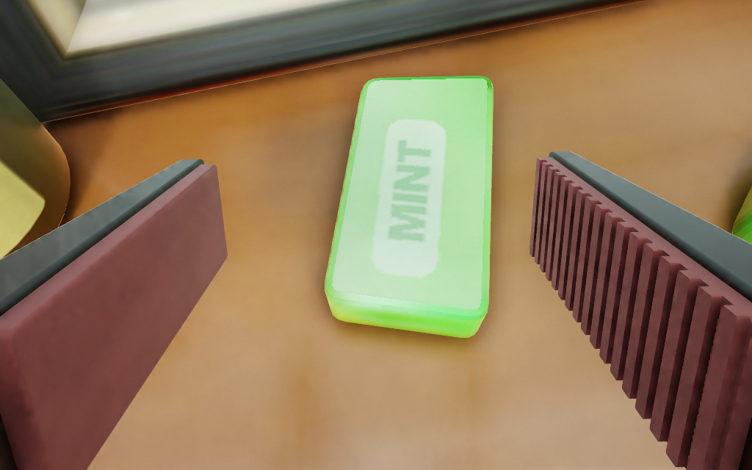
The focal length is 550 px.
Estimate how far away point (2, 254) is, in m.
0.172
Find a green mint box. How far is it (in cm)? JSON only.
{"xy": [429, 202], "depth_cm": 17.0}
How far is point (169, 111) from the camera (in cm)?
21.6
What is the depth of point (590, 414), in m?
0.164
